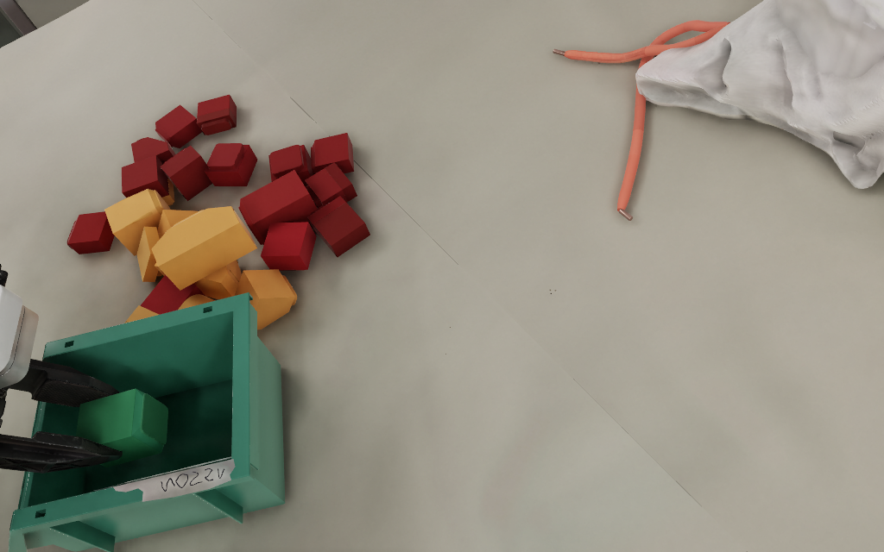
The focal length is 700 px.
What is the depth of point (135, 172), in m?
0.60
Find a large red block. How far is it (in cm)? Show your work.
Location: (285, 200)
Edges: (247, 226), (309, 193)
Apparent span = √((309 − 247)² + (226 − 193)²) = 70 px
True span ≈ 5.3 cm
Distance = focal length × true span ÷ apparent span = 700 × 5.3 ÷ 70 = 53.0 cm
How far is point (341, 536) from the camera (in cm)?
42.5
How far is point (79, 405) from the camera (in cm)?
44.0
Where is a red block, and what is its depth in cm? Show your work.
Location: (331, 216)
Edges: (321, 237), (356, 213)
Apparent span = √((356 − 321)² + (237 − 213)²) = 42 px
True span ≈ 3.3 cm
Distance = focal length × true span ÷ apparent span = 700 × 3.3 ÷ 42 = 55.0 cm
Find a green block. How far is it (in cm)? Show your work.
Location: (128, 423)
Edges: (114, 394), (132, 460)
Apparent span = √((132 − 114)² + (460 − 394)²) = 68 px
True span ≈ 4.4 cm
Distance = focal length × true span ÷ apparent span = 700 × 4.4 ÷ 68 = 45.3 cm
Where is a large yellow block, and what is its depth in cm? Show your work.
Location: (183, 265)
Edges: (158, 267), (242, 221)
Apparent span = √((242 − 158)² + (267 − 221)²) = 96 px
True span ≈ 6.5 cm
Distance = focal length × true span ÷ apparent span = 700 × 6.5 ÷ 96 = 47.4 cm
